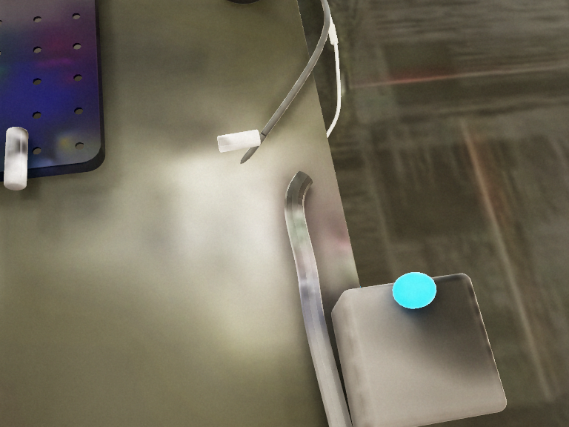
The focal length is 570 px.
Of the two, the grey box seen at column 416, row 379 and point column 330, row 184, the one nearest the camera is the grey box seen at column 416, row 379.
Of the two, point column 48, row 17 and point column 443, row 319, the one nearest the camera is point column 443, row 319.
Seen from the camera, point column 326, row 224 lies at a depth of 35cm.
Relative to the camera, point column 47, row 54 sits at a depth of 37cm.
